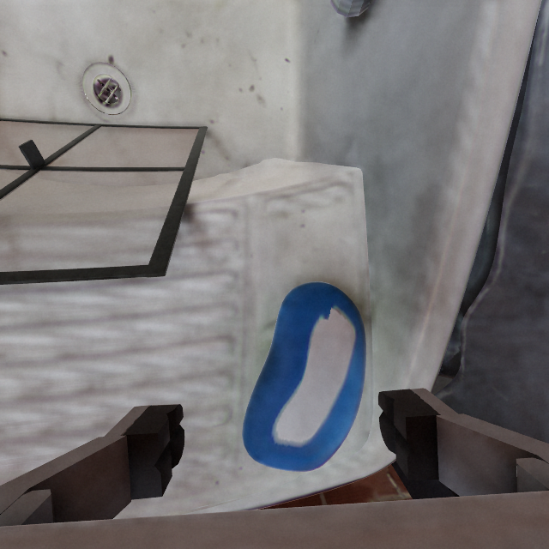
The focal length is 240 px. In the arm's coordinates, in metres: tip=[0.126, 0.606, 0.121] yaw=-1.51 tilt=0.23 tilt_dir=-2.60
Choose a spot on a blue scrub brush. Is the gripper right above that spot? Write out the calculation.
Blue scrub brush: pixel (286, 434)
Where the gripper would land: (261, 316)
Gap right in the picture ≈ 0.005 m
Gap up in the picture ≈ -0.042 m
Picture right, in the arm's axes = (cos(yaw), sin(yaw)) = (cos(-1.51), sin(-1.51)) = (0.061, -0.998)
Picture up, in the arm's axes = (-sin(yaw), cos(yaw)) = (0.998, 0.061)
Move = gap right * picture right + gap up * picture up = 0.005 * (0.061, -0.998) + (-0.042) * (0.998, 0.061) = (-0.042, -0.008) m
Target = tip + move = (0.126, 0.606) + (-0.042, -0.008) = (0.084, 0.598) m
Length of the move = sqrt((-0.042)^2 + (-0.008)^2) = 0.043 m
Lined up (within 0.02 m)? 0.043 >= 0.02, so no
